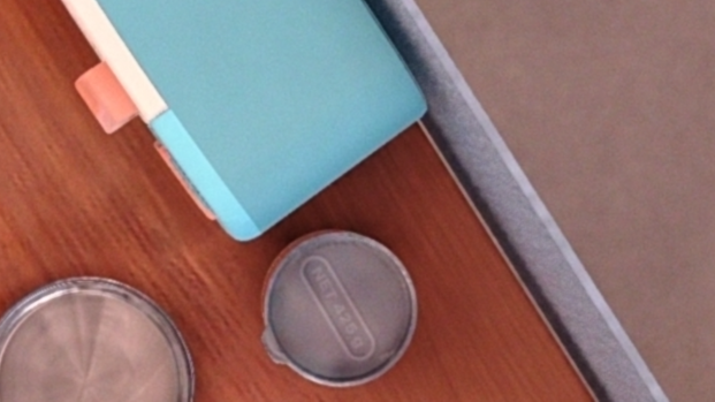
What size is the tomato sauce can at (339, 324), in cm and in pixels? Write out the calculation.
Real size ≈ 6.7 cm
Opposite edges: (339, 229), (339, 385)
Size in pixels = 385 - 229 = 156 px
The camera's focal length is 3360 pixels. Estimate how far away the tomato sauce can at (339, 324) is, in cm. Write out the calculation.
Depth = focal length * real size / size in pixels = 3360 * 6.7 / 156 = 144.3 cm
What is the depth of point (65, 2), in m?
1.518
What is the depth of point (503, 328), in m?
1.527
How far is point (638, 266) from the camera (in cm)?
224.1
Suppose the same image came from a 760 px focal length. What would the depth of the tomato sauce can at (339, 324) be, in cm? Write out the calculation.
Depth = focal length * real size / size in pixels = 760 * 6.7 / 156 = 32.6 cm
